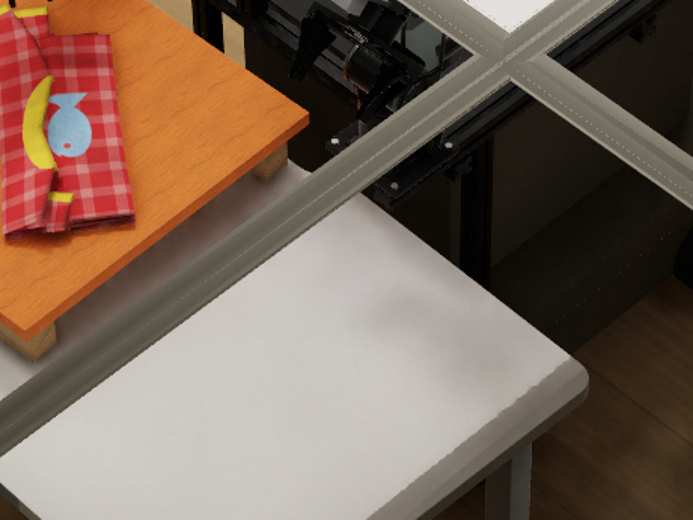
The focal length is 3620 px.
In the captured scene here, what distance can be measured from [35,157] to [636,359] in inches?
48.38

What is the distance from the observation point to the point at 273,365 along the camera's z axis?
4.306m

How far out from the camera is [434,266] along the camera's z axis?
173.43 inches

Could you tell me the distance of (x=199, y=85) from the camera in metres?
4.482

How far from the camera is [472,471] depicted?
419.8cm

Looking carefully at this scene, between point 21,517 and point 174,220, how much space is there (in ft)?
2.938

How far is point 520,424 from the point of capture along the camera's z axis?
4.242 metres

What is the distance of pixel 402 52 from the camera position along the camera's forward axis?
4.355m

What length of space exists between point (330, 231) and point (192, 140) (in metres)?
0.203

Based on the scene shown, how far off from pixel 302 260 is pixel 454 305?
198 mm

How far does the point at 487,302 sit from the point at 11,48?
0.680m

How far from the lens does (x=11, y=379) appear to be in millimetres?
4299

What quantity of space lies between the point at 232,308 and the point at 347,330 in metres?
0.143

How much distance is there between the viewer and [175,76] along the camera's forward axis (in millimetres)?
4493

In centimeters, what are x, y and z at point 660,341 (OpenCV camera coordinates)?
(45.9, 11.9, 529.5)

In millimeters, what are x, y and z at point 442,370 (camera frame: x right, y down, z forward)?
(114, 131, 4298)

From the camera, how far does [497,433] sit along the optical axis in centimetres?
423.4

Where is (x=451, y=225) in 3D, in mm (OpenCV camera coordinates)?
(142, -47, 4907)
